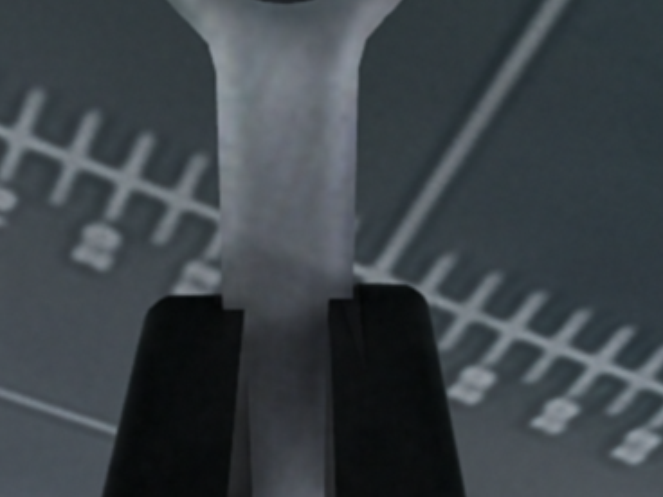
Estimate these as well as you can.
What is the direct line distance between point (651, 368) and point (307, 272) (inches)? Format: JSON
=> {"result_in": 6.6}
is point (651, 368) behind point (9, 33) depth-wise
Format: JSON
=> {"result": true}
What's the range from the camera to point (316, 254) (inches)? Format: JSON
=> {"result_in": 2.7}
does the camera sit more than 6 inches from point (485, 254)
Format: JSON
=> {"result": true}
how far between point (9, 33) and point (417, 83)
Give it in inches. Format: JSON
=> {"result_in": 2.7}
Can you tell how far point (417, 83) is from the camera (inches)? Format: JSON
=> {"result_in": 7.2}
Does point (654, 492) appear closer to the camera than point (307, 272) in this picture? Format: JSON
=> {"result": false}
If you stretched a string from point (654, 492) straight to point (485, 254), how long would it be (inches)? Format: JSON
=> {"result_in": 3.0}
